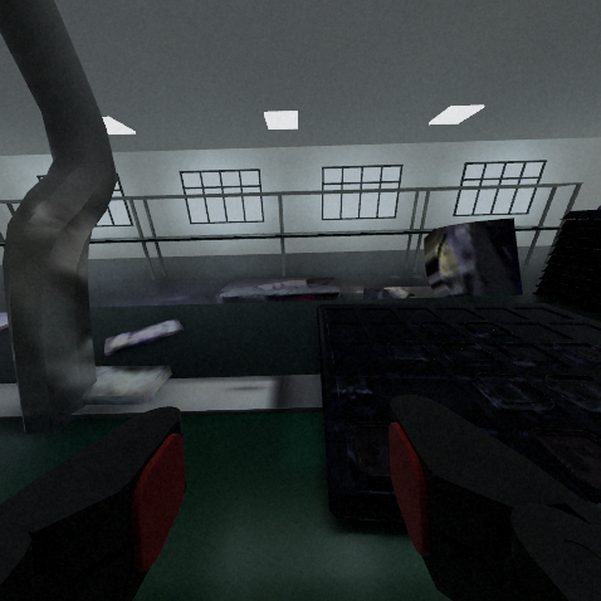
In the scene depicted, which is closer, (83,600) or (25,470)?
(83,600)

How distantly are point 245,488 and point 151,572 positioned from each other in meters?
0.06

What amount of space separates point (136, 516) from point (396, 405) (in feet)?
0.35

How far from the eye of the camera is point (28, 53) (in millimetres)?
182

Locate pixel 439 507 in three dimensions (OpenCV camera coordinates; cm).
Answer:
(4.3, 6.4, 6.3)

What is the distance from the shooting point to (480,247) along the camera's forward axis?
56.9 cm

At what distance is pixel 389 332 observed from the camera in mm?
321

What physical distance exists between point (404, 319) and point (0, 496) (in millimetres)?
474

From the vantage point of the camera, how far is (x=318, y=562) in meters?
0.12

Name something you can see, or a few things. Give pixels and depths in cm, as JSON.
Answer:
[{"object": "pale flat slab", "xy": [137, 338], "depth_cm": 33.2}, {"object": "black tray", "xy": [351, 357], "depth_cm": 26.5}]

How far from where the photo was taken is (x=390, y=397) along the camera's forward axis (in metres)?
0.21

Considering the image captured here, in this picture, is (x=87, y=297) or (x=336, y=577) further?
(x=87, y=297)

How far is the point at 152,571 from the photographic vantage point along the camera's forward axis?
12.0cm

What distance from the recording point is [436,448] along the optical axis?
7.3 cm

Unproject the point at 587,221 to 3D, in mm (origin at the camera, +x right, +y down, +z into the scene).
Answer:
(578, -161, 393)

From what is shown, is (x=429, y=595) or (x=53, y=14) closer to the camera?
(x=429, y=595)

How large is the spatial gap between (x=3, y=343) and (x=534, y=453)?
2.373ft

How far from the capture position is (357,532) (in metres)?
0.13
